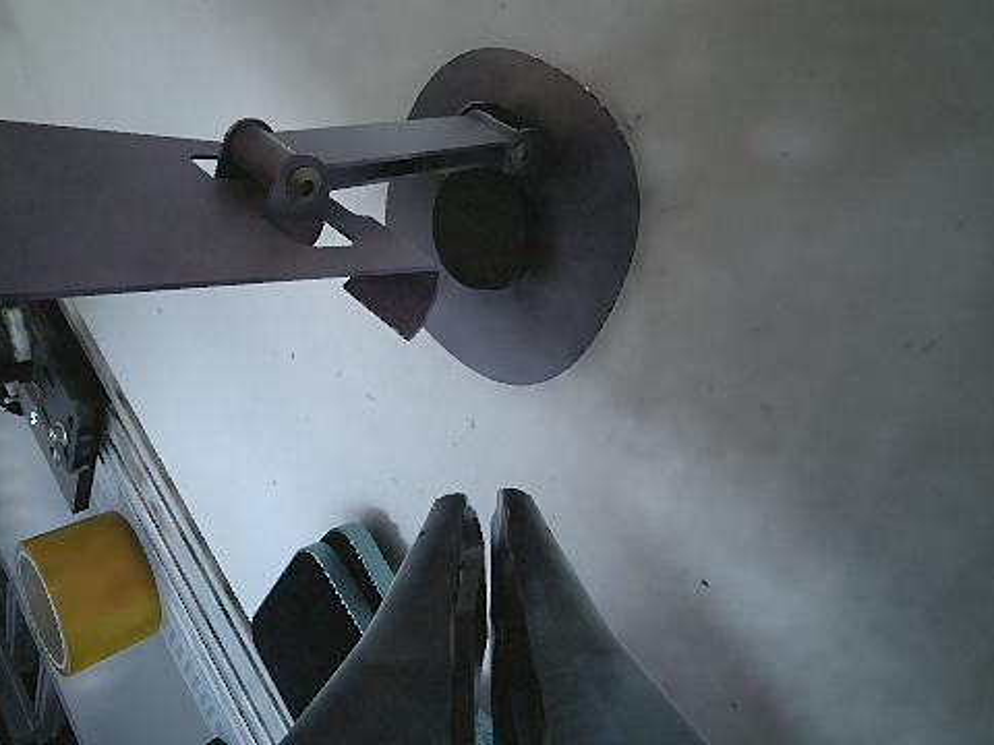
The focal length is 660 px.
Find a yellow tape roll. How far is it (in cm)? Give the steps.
Position in the image: (75, 615)
Edges: (64, 525), (115, 653)
Size in the image = √((115 − 64)² + (653 − 525)²) = 138 px
Physical size ≈ 8.8 cm
Depth = focal length × physical size / size in the image = 660 × 8.8 / 138 = 42.1 cm
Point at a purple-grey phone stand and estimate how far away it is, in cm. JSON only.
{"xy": [539, 150], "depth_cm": 15.7}
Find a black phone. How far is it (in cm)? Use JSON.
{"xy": [367, 578], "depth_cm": 23.3}
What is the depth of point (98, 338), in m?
0.408
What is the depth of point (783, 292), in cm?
13.2
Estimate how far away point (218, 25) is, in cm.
24.4
